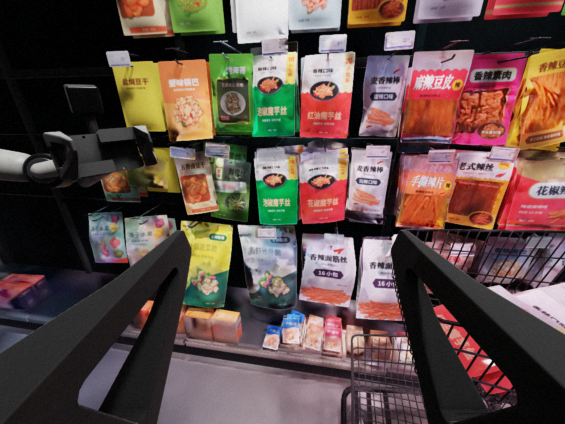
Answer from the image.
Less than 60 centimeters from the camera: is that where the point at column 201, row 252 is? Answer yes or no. no
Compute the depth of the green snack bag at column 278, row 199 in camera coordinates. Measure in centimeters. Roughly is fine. Looks like 99 centimeters.
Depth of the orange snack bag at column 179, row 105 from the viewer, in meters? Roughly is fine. Depth: 0.89 meters.
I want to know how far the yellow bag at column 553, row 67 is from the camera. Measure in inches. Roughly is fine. Somewhere near 29 inches.
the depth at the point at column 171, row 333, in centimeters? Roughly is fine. The depth is 10 centimeters.
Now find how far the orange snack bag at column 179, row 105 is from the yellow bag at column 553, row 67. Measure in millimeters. Approximately 1185 millimeters.
